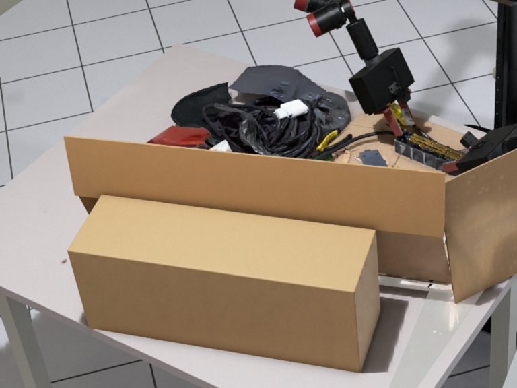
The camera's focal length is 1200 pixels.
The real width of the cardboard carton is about 0.27 meters.
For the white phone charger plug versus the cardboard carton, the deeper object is the white phone charger plug.
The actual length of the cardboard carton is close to 0.59 meters.
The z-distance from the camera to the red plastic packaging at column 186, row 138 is 2.72 meters.
